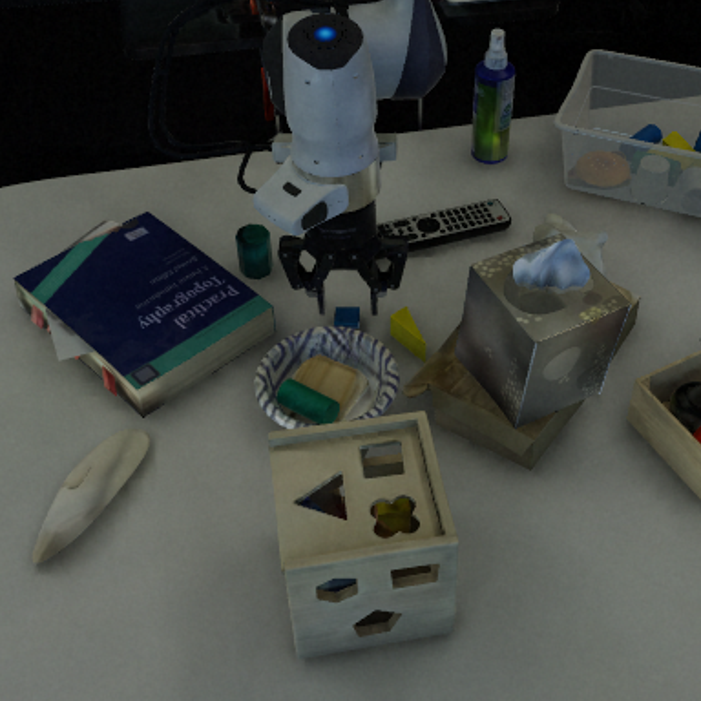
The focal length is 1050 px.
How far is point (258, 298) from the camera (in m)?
1.173
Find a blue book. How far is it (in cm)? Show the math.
Pixel: (190, 313)
Edges: (60, 361), (212, 259)
Apparent size = sqrt((212 - 60)^2 + (361 - 259)^2) = 183 px
True size: about 21.1 cm
Depth = focal length * true size / apparent size = 1050 * 21.1 / 183 = 121.1 cm
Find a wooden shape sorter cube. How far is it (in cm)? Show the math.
Pixel: (413, 586)
Edges: (350, 420), (382, 644)
Apparent size = sqrt((382 - 350)^2 + (644 - 420)^2) = 226 px
True size: about 19.7 cm
Depth = focal length * true size / apparent size = 1050 * 19.7 / 226 = 91.5 cm
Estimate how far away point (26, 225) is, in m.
1.328
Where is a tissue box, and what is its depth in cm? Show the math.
Pixel: (563, 349)
Edges: (474, 379), (602, 275)
Apparent size = sqrt((602 - 474)^2 + (379 - 275)^2) = 165 px
True size: about 16.7 cm
Depth = focal length * true size / apparent size = 1050 * 16.7 / 165 = 106.3 cm
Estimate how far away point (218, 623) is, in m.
0.933
